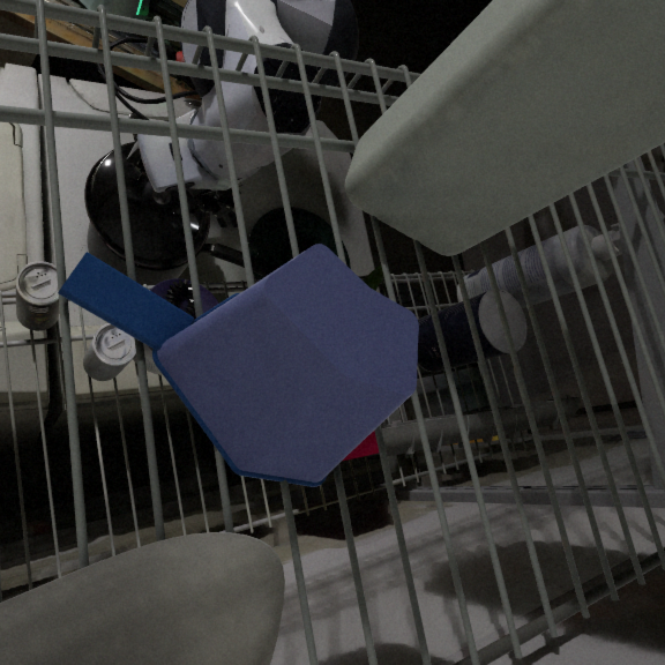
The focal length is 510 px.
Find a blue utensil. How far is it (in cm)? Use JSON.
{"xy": [314, 336], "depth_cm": 16.6}
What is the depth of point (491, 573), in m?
0.359
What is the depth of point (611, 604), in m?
0.279
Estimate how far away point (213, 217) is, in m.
1.020
